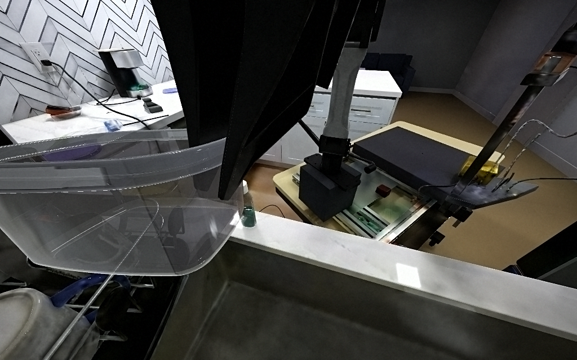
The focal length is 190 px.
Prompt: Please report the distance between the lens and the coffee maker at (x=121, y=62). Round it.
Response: Around 111 centimetres.

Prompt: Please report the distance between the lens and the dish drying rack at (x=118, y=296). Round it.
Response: Around 20 centimetres.

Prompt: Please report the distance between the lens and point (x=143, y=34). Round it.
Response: Around 139 centimetres.

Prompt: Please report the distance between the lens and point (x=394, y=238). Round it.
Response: Around 57 centimetres.

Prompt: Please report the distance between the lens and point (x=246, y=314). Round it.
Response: Around 49 centimetres.

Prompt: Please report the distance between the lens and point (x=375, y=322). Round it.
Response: Around 45 centimetres.

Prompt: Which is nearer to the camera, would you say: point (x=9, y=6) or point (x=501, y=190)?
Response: Point (x=501, y=190).

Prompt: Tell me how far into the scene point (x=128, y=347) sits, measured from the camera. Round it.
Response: Around 26 centimetres.

